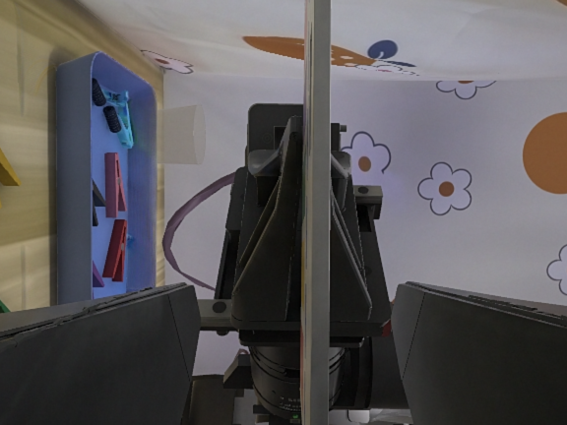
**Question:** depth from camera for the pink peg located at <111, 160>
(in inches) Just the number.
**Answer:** 20.3

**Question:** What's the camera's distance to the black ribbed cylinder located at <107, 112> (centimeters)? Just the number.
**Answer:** 50.4

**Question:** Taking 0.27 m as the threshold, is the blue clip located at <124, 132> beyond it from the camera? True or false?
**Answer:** True

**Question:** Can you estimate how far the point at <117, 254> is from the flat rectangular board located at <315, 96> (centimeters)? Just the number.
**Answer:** 49.1

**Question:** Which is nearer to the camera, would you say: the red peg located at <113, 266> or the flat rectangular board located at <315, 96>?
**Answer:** flat rectangular board

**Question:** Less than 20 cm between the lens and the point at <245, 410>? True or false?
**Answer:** False

